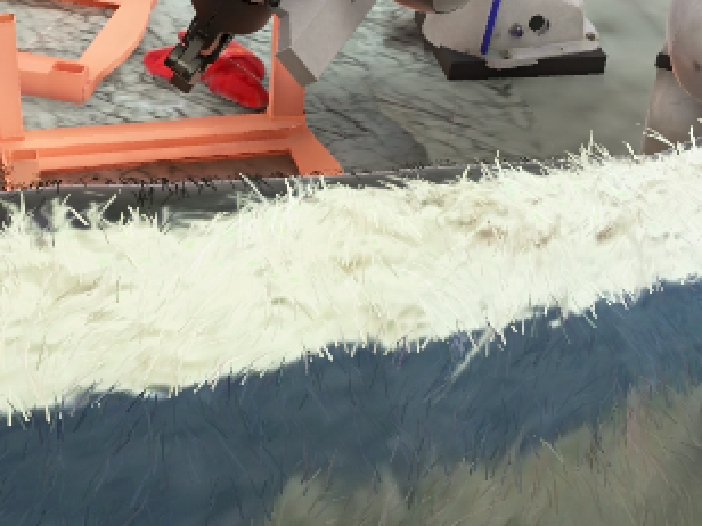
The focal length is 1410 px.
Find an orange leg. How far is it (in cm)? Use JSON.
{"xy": [1, 53], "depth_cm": 144.3}
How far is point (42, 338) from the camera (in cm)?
62.4
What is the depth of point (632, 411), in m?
0.62
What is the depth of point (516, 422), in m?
0.61
